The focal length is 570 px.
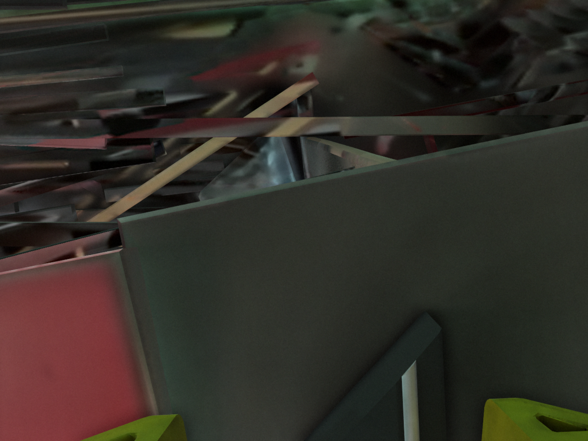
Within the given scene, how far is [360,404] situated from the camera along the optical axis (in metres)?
0.100

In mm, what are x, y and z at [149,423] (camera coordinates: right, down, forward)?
(-22, 31, 86)

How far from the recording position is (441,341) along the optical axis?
0.095 metres

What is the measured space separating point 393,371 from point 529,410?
23 mm

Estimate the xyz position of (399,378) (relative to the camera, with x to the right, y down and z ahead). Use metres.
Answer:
(0.017, 0.026, 0.094)

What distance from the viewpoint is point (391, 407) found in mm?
94

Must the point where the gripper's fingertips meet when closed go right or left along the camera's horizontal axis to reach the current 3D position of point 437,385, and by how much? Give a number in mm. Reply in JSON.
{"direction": "right", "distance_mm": 17}

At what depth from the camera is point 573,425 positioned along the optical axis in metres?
0.078

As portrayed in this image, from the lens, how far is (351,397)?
0.351 ft

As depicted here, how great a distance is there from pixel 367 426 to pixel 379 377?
0.035ft

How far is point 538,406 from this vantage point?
8.3 centimetres

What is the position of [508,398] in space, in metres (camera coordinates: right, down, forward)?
(0.033, 0.027, 0.087)

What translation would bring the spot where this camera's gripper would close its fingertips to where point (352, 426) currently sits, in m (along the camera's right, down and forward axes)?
(0.003, -0.001, 0.002)

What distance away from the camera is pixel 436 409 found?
95mm

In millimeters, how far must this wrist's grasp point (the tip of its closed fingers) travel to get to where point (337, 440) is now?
3

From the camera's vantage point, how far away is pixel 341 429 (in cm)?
9.9

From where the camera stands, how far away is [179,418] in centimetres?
9.1

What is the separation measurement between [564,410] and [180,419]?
0.058m
